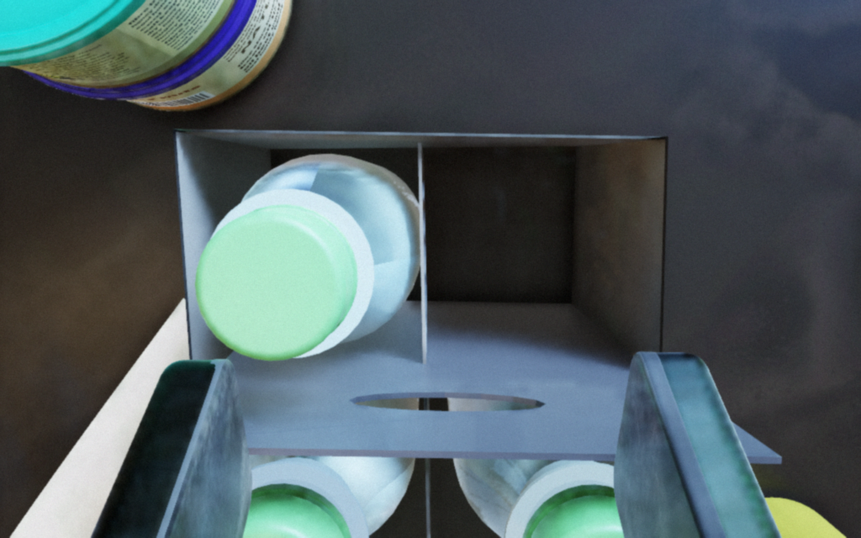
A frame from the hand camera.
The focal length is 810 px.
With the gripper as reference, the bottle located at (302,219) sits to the left.
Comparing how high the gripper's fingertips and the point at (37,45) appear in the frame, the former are lower.
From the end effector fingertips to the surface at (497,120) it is 211 millimeters.
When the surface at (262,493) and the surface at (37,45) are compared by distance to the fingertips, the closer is the surface at (262,493).
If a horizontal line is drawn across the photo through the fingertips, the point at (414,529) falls below it.
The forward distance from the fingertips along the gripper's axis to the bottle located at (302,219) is 46 millimeters.
